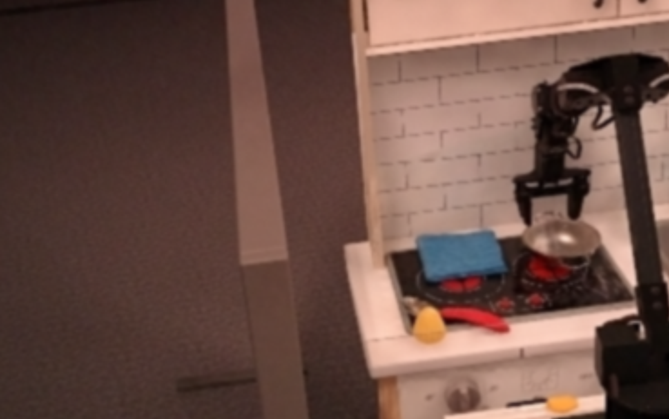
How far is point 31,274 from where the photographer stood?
8.858 ft

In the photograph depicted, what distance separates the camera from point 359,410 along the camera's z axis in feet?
6.854

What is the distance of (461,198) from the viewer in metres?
1.382

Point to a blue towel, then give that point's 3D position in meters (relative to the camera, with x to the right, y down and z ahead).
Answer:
(466, 256), at (0.168, 0.060, 1.317)

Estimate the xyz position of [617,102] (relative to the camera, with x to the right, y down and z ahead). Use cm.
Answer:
(26.2, -9.9, 96.2)

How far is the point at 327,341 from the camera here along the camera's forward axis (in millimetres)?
2314

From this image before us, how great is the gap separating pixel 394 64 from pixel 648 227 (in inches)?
17.56

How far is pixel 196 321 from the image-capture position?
243.3cm

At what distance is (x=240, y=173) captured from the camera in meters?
1.070

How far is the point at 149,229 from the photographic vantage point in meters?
2.869

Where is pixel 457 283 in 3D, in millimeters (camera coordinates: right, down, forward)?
(152, 92, 1277)

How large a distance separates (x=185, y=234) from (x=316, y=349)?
2.251ft

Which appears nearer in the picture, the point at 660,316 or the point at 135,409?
the point at 660,316

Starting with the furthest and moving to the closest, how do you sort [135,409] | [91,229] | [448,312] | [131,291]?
[91,229] > [131,291] > [135,409] > [448,312]

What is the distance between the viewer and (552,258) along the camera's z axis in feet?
4.144

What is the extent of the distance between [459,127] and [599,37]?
0.675 feet

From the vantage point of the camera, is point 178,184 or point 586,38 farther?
point 178,184

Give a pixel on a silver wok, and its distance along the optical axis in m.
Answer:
[564,245], 1.329 m

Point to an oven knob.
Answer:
(455, 394)

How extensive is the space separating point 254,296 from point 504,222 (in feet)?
1.880
